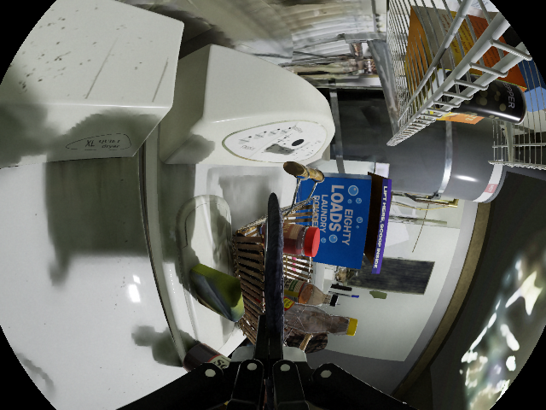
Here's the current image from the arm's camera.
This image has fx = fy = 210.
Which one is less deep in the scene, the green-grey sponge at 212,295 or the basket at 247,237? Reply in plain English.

The green-grey sponge is in front.

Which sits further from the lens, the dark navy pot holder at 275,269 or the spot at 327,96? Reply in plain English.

The spot at 327,96, by depth.

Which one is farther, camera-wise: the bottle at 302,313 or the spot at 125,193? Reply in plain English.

It would be the bottle at 302,313.

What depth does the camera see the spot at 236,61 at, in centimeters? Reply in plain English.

About 18.8 centimeters.

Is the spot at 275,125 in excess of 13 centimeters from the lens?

Yes

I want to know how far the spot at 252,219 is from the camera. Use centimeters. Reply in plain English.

The camera is 43.0 centimeters from the spot at 252,219.

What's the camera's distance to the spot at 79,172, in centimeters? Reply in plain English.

I'd say 13.4 centimeters.

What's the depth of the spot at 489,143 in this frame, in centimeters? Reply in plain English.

Roughly 51.7 centimeters from the viewpoint.

